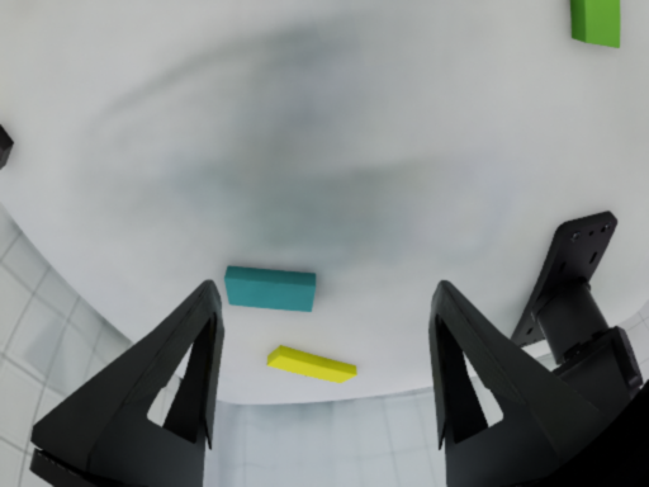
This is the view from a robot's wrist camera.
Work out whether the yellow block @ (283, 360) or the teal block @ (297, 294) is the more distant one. The yellow block
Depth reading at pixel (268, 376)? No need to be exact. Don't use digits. Thirty-four centimetres
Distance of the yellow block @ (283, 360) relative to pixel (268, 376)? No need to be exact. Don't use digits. Eight centimetres
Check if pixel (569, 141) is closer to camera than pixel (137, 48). Nope
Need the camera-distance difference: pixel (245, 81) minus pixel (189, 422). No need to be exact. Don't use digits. Three centimetres
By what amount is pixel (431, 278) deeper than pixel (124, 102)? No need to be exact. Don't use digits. Ten centimetres
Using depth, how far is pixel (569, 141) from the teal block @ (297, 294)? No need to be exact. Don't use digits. Twenty-one centimetres
